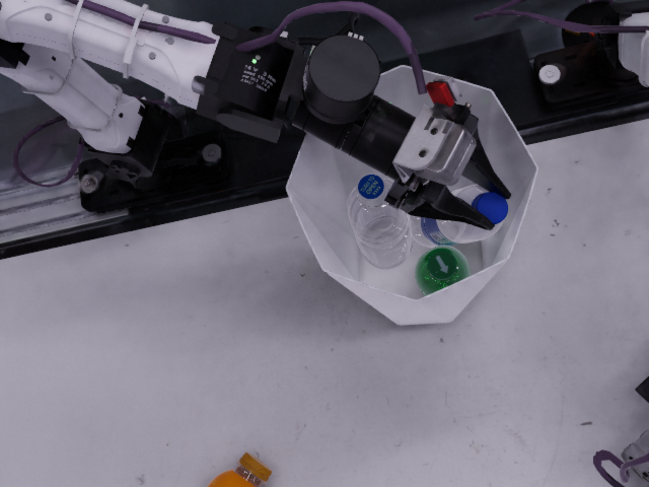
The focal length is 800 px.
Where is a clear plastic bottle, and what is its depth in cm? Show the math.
Position in the image: (373, 225)
Edge pixels: (355, 234), (408, 216)
Size in pixels = sqrt((408 - 355)**2 + (234 - 216)**2) = 56 px
Real size ~ 6.1 cm
Depth = focal length * real size / size in pixels = 800 * 6.1 / 56 = 87.1 cm
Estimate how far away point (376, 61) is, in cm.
61.9
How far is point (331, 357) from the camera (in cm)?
96.8
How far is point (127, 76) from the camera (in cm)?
68.3
